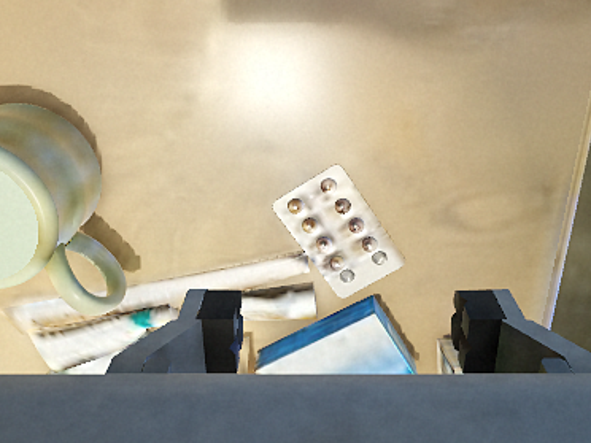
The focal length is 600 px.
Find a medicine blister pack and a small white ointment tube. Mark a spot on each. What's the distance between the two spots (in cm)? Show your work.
Medicine blister pack: at (331, 223), depth ≈ 44.0 cm
Small white ointment tube: at (302, 296), depth ≈ 45.6 cm
Gap across the image ≈ 6.0 cm
Depth gap = 45.6 − 44.0 = 1.6 cm
Distance = √(gap across the image² + depth gap²) = √(6.0² + 1.6²) = 6.2 cm
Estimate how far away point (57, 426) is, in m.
0.11
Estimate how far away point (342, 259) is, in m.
0.45
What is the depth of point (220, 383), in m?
0.12
